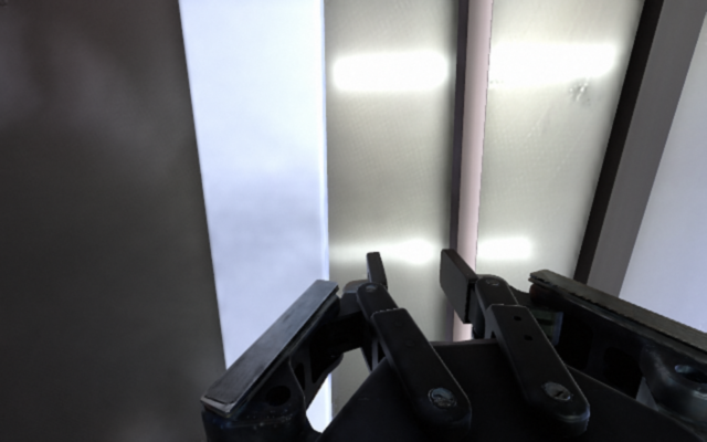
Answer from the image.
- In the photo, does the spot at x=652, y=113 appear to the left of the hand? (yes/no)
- no
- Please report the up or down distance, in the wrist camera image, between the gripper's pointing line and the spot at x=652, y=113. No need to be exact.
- up: 8 centimetres
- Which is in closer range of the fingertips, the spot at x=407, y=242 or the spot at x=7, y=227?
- the spot at x=407, y=242
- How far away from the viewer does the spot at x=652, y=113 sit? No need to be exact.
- 19 centimetres
